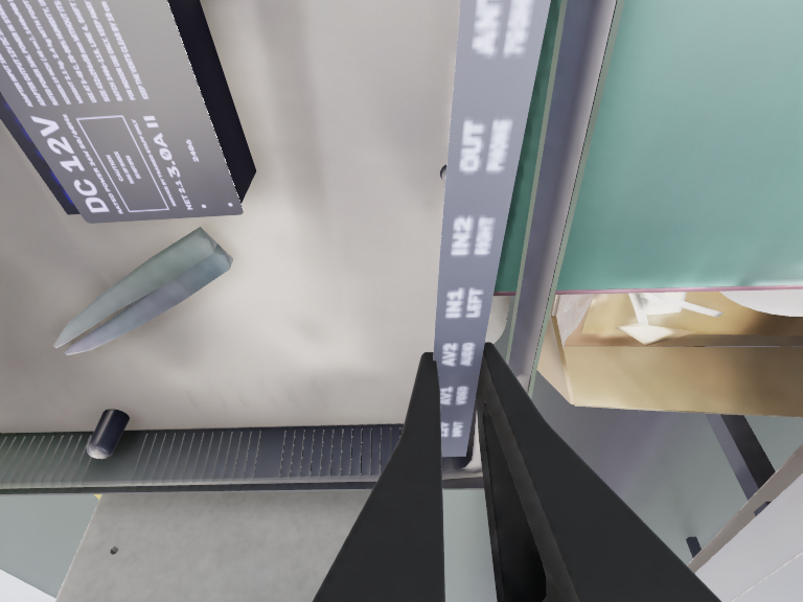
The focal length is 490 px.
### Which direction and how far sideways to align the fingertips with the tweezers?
Left by 4.2in

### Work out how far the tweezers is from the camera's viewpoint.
7.5in

